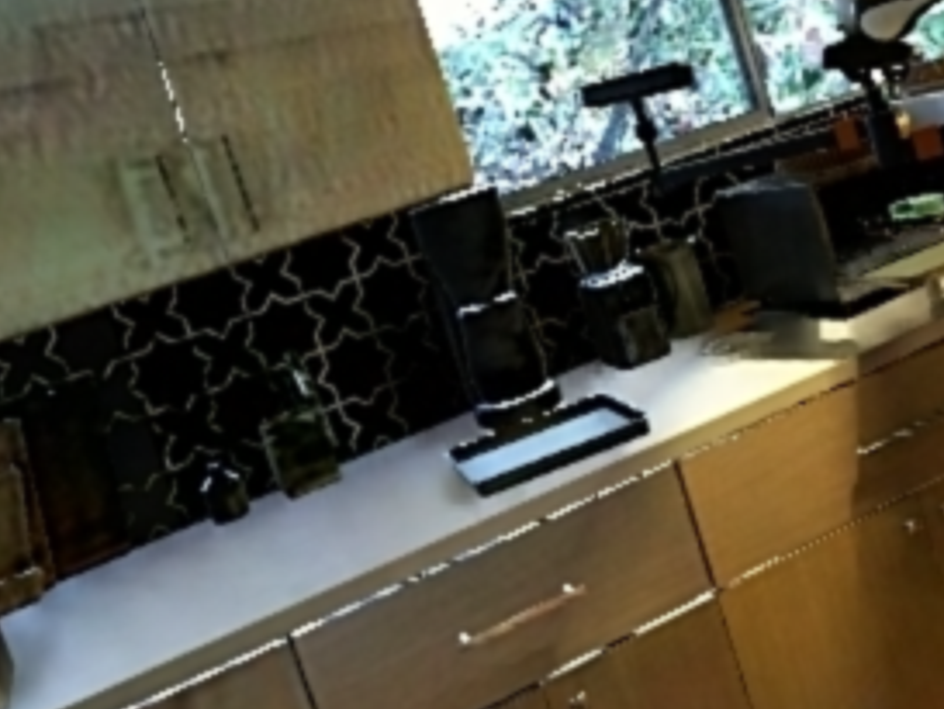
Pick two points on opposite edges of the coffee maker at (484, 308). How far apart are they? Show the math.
Real span: about 14.9 cm
Edges: (443, 322), (518, 298)
Apparent span = sqrt((518 - 443)^2 + (322 - 298)^2) = 79 px
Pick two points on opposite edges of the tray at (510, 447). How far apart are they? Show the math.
Real span: about 30.5 cm
Edges: (460, 476), (636, 408)
Apparent span = sqrt((636 - 460)^2 + (476 - 408)^2) = 189 px
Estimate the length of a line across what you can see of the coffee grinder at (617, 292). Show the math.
Real span: about 29.1 cm
Edges: (595, 221), (640, 365)
Apparent span = sqrt((640 - 595)^2 + (365 - 221)^2) = 151 px
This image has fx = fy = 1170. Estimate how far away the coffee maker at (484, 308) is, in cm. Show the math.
Distance from the camera = focal length * real span / apparent span = 1170 * 14.9 / 79 = 220.7 cm
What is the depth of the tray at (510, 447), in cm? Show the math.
Distance from the camera = focal length * real span / apparent span = 1170 * 30.5 / 189 = 188.8 cm
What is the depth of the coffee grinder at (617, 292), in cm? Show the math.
Distance from the camera = focal length * real span / apparent span = 1170 * 29.1 / 151 = 225.5 cm
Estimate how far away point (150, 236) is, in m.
1.772
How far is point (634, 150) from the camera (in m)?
2.510
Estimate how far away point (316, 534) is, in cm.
180.8
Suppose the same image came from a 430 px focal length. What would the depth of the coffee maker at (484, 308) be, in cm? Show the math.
Distance from the camera = focal length * real span / apparent span = 430 * 14.9 / 79 = 81.1 cm
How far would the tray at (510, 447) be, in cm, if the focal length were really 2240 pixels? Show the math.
Distance from the camera = focal length * real span / apparent span = 2240 * 30.5 / 189 = 361.5 cm
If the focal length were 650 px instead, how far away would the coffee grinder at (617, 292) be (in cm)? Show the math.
Distance from the camera = focal length * real span / apparent span = 650 * 29.1 / 151 = 125.3 cm
